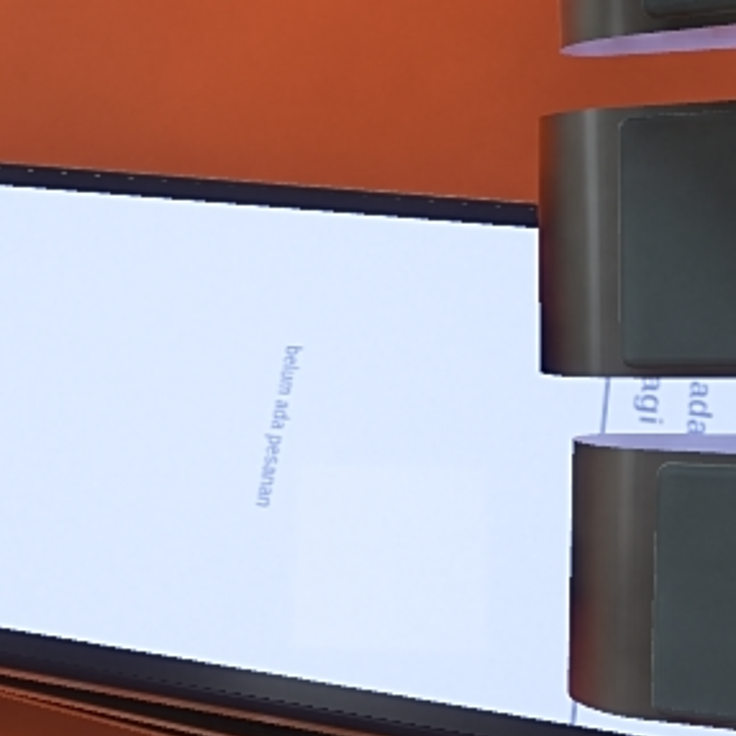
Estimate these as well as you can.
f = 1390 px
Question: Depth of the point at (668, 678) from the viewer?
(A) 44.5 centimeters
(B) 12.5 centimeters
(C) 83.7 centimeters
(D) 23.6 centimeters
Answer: B

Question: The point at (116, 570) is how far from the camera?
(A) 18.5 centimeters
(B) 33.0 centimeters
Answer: A

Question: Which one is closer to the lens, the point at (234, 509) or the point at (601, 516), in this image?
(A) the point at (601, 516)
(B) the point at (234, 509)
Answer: A

